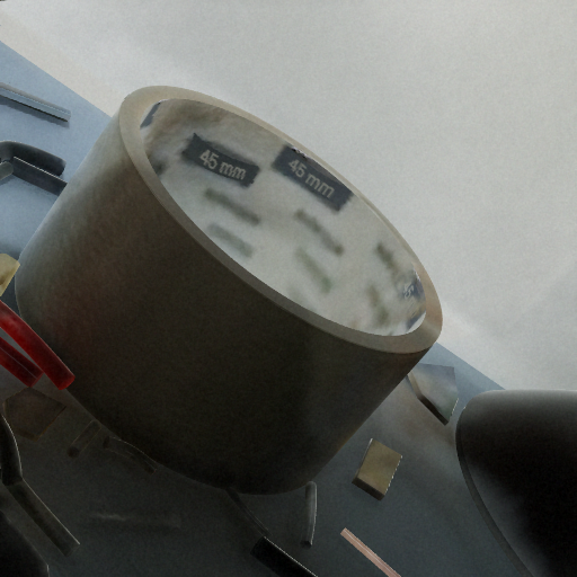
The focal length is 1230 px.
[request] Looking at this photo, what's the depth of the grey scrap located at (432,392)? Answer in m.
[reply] 0.350 metres.
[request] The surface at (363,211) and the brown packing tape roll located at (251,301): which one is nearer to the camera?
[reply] The brown packing tape roll located at (251,301).
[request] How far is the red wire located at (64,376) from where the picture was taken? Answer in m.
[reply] 0.239 metres.
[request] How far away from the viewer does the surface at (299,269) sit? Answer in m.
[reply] 0.314 metres.
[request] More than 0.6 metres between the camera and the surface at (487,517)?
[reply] No.
